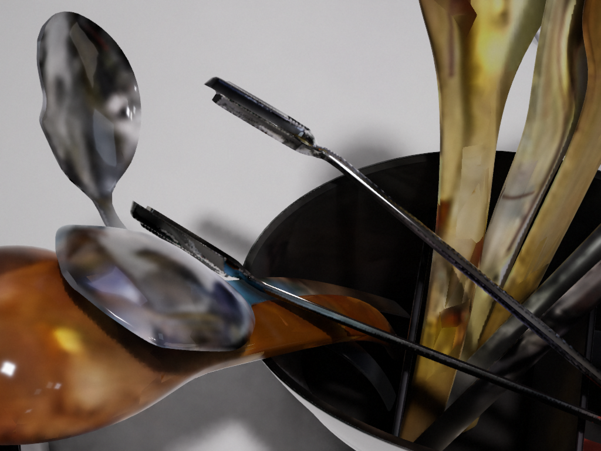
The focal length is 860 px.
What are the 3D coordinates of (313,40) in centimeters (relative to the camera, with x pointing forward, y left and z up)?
(53.1, -0.8, 11.5)

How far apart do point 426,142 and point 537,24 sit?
226 mm

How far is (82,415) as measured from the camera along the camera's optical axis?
0.769 feet

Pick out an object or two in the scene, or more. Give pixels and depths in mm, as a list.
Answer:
- steel serving spoon [202,303]: 251 mm

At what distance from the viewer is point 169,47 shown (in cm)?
53.6

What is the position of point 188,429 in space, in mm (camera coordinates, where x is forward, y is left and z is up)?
(450, 59, -107)

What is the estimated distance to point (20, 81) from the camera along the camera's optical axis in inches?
21.02

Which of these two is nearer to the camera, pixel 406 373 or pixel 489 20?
pixel 489 20

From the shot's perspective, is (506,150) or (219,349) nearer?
(219,349)

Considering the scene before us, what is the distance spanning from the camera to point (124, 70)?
29.4cm

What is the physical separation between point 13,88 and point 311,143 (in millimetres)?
288

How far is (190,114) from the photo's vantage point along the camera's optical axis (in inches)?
20.38

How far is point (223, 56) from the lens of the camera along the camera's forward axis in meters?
0.531

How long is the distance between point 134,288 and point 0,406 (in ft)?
0.150

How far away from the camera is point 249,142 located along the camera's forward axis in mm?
508

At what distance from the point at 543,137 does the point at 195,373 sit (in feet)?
0.459

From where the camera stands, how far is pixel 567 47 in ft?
0.859

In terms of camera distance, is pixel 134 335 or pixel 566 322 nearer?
pixel 134 335
